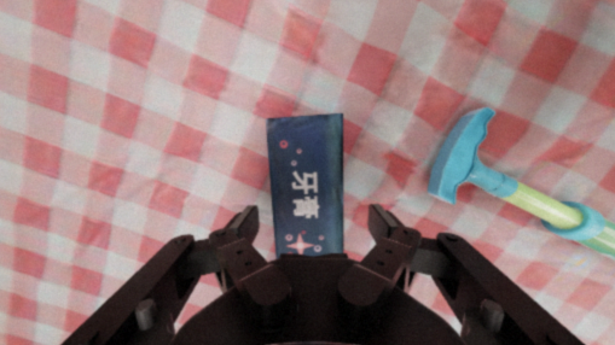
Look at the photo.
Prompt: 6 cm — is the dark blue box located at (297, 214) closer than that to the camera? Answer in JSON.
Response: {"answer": false}

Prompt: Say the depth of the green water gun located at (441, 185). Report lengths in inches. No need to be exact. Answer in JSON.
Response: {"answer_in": 6}

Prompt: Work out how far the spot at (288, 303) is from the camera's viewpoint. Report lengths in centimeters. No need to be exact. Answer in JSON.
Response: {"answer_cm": 6}

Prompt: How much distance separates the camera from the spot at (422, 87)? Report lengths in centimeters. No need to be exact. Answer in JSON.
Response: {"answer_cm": 15}

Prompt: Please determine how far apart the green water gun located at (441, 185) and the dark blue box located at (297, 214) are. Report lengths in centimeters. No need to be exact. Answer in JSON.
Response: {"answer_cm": 11}

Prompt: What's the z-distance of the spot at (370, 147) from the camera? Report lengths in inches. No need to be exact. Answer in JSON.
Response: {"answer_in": 6}

